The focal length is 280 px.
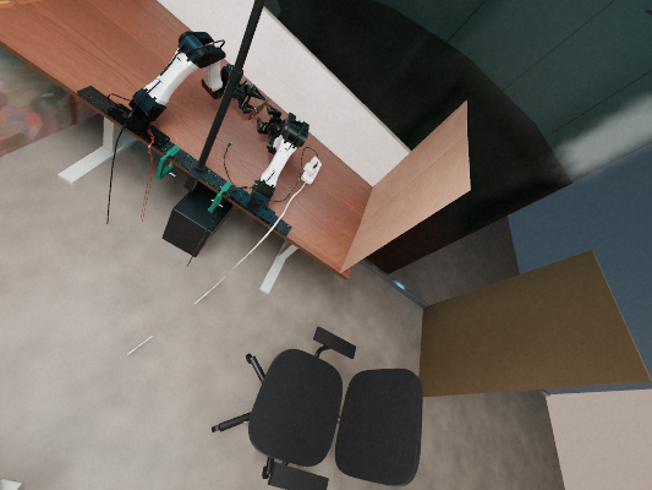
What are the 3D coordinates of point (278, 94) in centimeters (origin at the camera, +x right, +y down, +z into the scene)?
(-27.0, -88.9, 170.4)

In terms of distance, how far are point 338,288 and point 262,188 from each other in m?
1.39

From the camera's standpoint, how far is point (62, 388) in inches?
52.26

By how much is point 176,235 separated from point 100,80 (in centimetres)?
79.9

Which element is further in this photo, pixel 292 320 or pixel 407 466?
pixel 292 320

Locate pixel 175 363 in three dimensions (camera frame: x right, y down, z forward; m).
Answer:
(-0.783, 0.624, 1.575)

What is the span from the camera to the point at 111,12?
1.36 metres

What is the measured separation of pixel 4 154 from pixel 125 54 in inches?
34.43

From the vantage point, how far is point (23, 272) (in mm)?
1425

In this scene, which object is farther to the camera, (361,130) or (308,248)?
(361,130)

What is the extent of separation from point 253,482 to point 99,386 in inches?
35.31

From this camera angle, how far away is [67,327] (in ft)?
4.66

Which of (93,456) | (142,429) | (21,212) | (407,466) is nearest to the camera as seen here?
(407,466)

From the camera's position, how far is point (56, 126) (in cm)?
172.6

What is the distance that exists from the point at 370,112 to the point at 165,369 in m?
1.77

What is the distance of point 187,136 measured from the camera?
1.30 m

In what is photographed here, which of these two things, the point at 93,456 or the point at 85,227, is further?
the point at 85,227

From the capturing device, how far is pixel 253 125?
155.8 cm

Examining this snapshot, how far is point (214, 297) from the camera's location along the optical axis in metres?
1.83

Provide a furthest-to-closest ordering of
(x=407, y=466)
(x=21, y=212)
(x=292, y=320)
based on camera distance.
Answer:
(x=292, y=320) > (x=21, y=212) > (x=407, y=466)

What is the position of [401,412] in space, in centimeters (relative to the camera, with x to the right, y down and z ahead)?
(34.6, 74.6, 123.6)

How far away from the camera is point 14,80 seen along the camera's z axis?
1350 millimetres

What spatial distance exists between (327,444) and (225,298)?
101.7 centimetres
